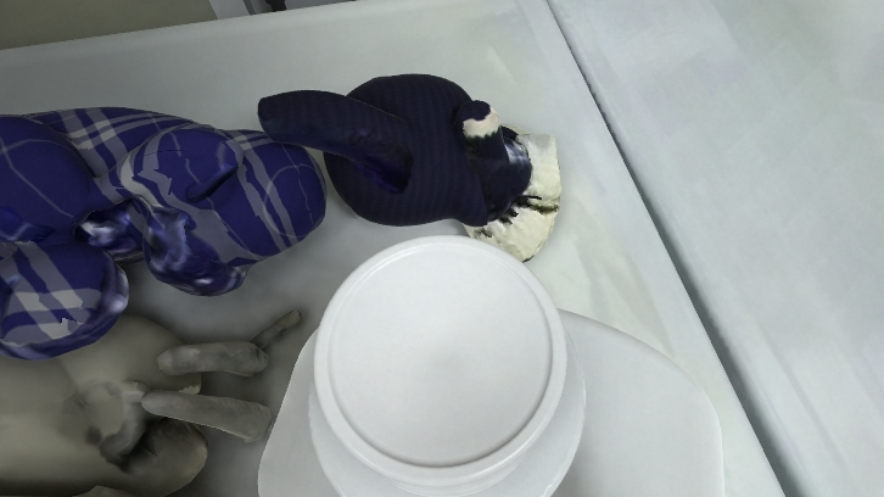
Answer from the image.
Q: Given the gripper's current pointing direction, how far ahead of the fingertips is the navy cloth at (441, 174), in inches?
A: 10.7
Q: Given the gripper's current pointing direction, how far ahead of the fingertips is the spot at (146, 138), in inches?
A: 10.0
Q: Given the gripper's current pointing direction, how far ahead of the fingertips is the spot at (297, 105), in inches?
A: 10.4
Q: Given the gripper's current pointing direction, how far ahead of the fingertips is the spot at (608, 341), in inches?
A: 1.9
Q: The navy cloth at (441, 174) sits on which side of the fingers, left or right?
A: left
